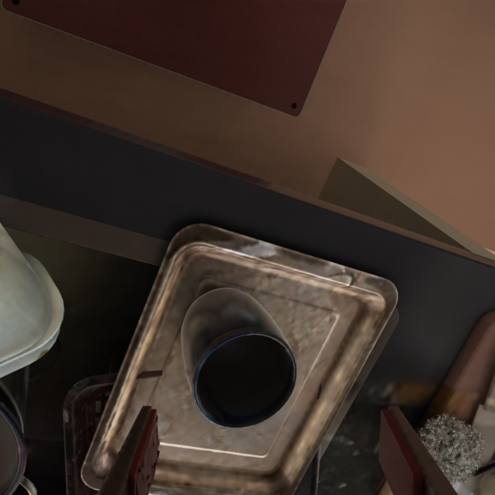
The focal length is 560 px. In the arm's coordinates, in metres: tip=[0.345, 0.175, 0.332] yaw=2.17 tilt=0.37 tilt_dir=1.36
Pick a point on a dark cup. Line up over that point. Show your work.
Dark cup: at (223, 327)
Spot straight below the gripper: (176, 208)
Error right in the picture ~ 0.017 m
Error up in the picture ~ -0.059 m
Picture right, in the arm's axes = (cos(yaw), sin(yaw)) = (cos(2.17), sin(2.17)) = (-0.564, 0.826)
Picture up, in the arm's axes = (-sin(yaw), cos(yaw)) = (-0.826, -0.564)
Move = error right * picture right + error up * picture up = 0.017 * (-0.564, 0.826) + (-0.059) * (-0.826, -0.564) = (0.039, 0.047) m
Goal = tip + move = (0.345, 0.175) + (0.039, 0.047) = (0.384, 0.222) m
Length of the move = sqrt(0.039**2 + 0.047**2) = 0.061 m
Lined up before moving (within 0.02 m)? 0.061 >= 0.02, so no
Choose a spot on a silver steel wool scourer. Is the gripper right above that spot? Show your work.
Silver steel wool scourer: at (464, 454)
Spot straight below the gripper: (176, 208)
Error right in the picture ~ 0.255 m
Error up in the picture ~ -0.259 m
Picture right, in the arm's axes = (cos(yaw), sin(yaw)) = (cos(2.17), sin(2.17)) = (-0.564, 0.826)
Picture up, in the arm's axes = (-sin(yaw), cos(yaw)) = (-0.826, -0.564)
Move = error right * picture right + error up * picture up = 0.255 * (-0.564, 0.826) + (-0.259) * (-0.826, -0.564) = (0.070, 0.357) m
Goal = tip + move = (0.345, 0.175) + (0.070, 0.357) = (0.415, 0.532) m
Length of the move = sqrt(0.070**2 + 0.357**2) = 0.364 m
Lined up (within 0.02 m)? 0.364 >= 0.02, so no
